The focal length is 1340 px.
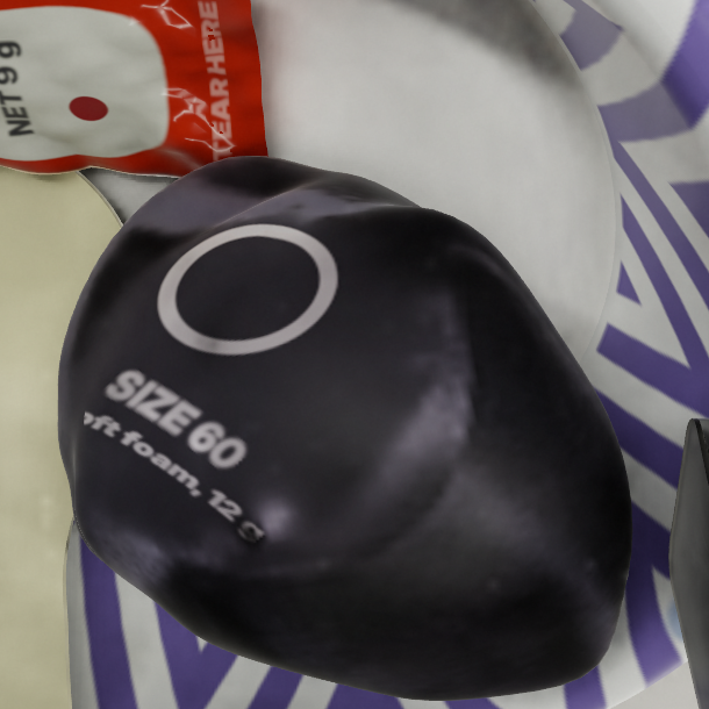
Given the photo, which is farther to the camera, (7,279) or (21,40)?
(7,279)

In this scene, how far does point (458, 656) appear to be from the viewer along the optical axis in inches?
5.22

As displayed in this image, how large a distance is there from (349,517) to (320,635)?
1.4 cm

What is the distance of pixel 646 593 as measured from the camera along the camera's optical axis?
0.164 metres

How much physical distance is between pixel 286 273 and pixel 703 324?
1.89 inches

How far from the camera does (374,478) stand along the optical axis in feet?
0.404

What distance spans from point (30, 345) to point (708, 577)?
99 mm

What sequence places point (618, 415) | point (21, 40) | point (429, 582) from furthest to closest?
point (618, 415), point (21, 40), point (429, 582)

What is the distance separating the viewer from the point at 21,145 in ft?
0.529

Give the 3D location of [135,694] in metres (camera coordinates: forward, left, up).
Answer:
(0.195, 0.031, -0.049)

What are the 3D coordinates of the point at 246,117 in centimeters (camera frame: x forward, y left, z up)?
(15.8, 1.3, 2.8)

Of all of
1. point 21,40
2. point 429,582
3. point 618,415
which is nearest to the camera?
point 429,582

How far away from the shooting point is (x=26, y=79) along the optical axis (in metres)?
0.153

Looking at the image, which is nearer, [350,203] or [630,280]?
[350,203]

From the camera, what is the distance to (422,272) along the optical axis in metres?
0.128

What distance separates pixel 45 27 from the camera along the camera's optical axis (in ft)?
0.486

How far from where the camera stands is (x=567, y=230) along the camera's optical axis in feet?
0.553

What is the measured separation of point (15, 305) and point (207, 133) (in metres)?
0.041

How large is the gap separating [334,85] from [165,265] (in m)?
0.033

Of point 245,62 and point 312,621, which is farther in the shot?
point 245,62

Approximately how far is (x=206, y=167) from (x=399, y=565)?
55 millimetres

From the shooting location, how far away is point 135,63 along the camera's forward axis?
151mm

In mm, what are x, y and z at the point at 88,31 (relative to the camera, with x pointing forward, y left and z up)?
(148, 29, 36)
